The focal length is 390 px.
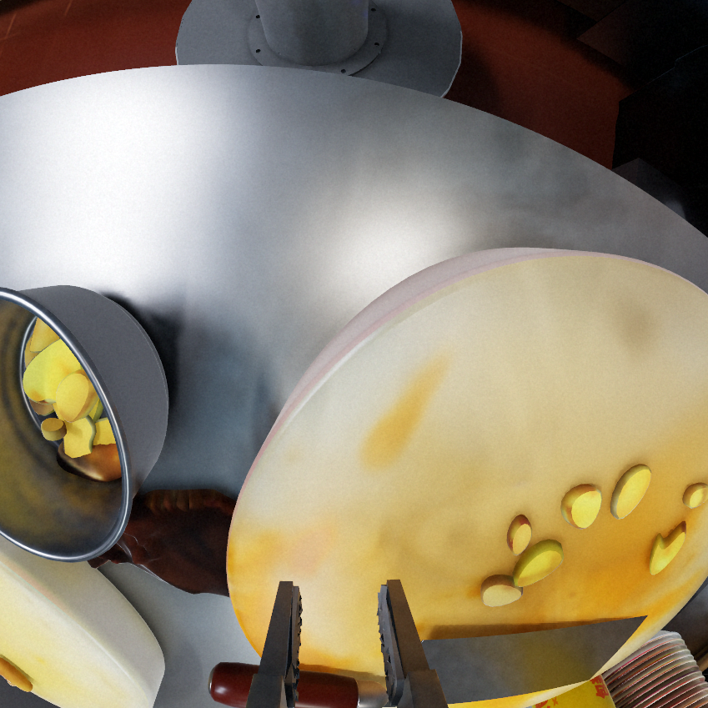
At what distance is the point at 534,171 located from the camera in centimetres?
19.7

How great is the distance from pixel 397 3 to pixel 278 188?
697mm

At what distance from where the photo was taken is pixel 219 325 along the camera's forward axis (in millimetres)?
215

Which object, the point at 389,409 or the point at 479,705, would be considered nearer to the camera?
the point at 389,409

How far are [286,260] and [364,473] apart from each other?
120 mm

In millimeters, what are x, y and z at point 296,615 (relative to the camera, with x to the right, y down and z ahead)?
(-16, 76, 95)

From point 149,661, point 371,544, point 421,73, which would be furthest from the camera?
point 421,73

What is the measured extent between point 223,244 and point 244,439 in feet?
0.39

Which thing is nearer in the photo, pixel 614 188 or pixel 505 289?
pixel 505 289

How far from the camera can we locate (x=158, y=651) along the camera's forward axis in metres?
0.28

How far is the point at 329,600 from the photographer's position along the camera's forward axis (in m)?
0.17

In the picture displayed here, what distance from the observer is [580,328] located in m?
0.14

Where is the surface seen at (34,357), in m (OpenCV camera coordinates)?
(-0.208, -0.006, 0.196)

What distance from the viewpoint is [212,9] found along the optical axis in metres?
0.53

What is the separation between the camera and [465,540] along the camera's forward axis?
0.542ft

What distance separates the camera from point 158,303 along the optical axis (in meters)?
0.21

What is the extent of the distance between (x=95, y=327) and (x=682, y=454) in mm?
313

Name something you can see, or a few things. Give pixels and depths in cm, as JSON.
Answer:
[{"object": "steel cleaver", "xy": [568, 649], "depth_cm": 19.1}]
